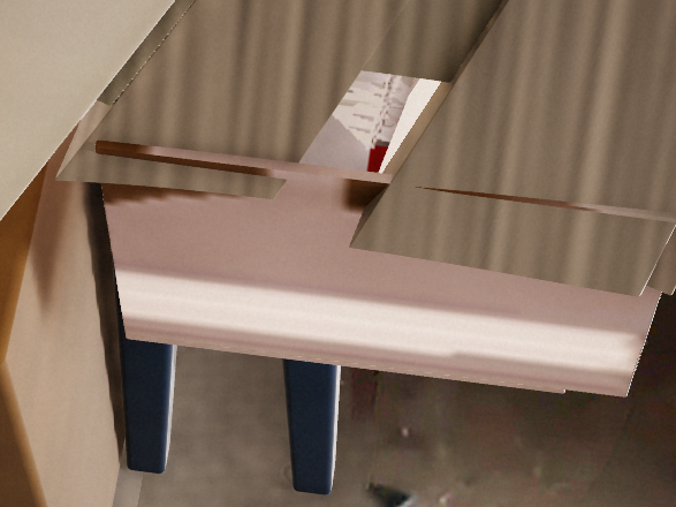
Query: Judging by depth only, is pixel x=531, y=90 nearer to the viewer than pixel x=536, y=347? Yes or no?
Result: yes
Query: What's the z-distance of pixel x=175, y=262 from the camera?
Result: 118.6 cm
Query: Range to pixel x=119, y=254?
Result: 118.6 cm
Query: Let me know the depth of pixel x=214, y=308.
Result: 123.1 cm
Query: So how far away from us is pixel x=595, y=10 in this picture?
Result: 103.9 cm
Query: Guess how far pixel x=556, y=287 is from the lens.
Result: 115.4 cm
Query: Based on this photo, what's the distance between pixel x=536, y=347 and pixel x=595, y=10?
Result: 24.7 cm
